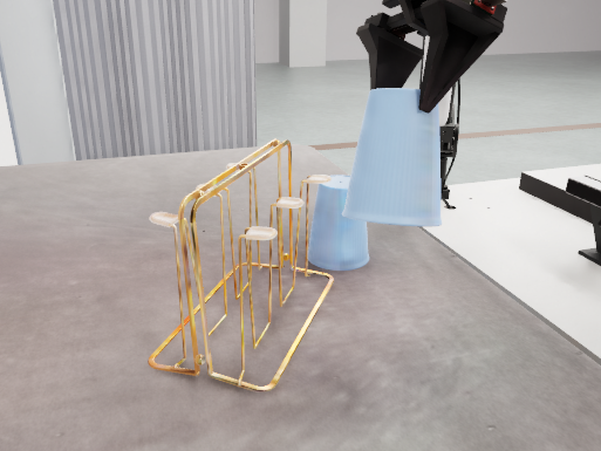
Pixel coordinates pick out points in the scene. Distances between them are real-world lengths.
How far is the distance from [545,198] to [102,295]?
0.732 meters

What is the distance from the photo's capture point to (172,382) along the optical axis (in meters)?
0.498

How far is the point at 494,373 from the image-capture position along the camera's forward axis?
520 mm

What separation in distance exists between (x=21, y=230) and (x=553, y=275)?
0.748m

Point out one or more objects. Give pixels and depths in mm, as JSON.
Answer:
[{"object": "gold wire cup rack", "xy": [261, 232], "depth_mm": 459}]

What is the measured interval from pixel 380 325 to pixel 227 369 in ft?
0.568

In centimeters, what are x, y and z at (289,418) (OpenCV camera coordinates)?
(-0.9, 16.1, 45.9)

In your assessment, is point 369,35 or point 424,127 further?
point 369,35

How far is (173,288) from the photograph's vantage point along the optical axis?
0.653 metres

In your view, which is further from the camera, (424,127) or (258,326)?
(258,326)

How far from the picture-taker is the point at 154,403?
0.472 m

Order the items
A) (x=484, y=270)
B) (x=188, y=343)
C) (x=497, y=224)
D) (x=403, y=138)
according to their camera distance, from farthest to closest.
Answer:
(x=497, y=224) → (x=484, y=270) → (x=188, y=343) → (x=403, y=138)

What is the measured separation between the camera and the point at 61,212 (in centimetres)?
87.3

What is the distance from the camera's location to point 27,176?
3.426 ft

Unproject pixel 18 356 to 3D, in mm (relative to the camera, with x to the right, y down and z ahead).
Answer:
(-277, 129, 527)

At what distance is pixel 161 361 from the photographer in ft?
1.723

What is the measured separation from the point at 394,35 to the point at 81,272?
1.555 ft

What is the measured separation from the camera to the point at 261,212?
883 millimetres
